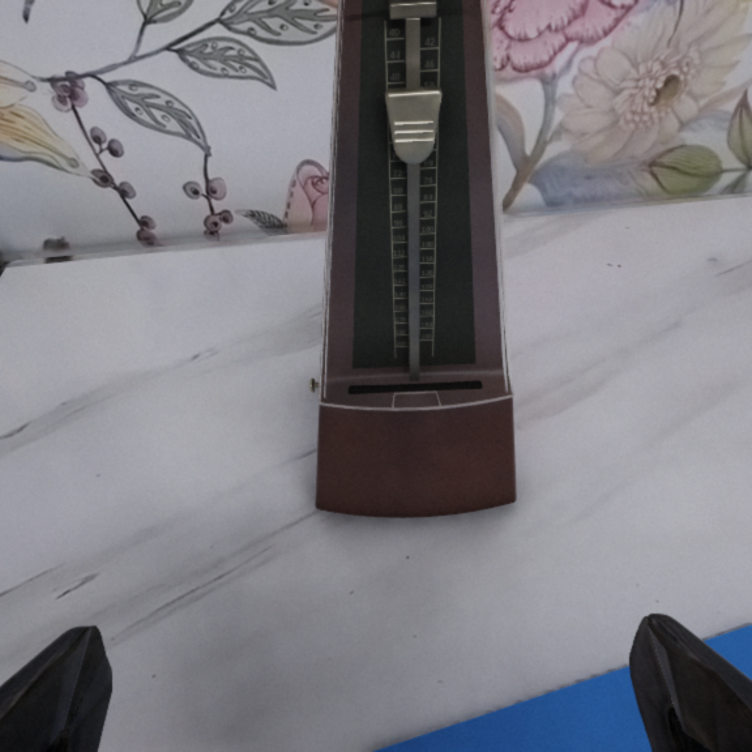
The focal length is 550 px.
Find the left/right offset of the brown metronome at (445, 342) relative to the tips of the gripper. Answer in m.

I'd say 0.027 m right.

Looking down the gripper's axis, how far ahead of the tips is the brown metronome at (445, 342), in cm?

Estimated 11.0 cm.

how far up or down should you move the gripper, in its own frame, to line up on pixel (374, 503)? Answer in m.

It's 0.076 m down in the gripper's frame.

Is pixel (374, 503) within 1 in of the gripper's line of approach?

no

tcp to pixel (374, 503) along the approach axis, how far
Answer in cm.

About 12.8 cm, forward only.

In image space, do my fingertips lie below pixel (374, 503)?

Yes.

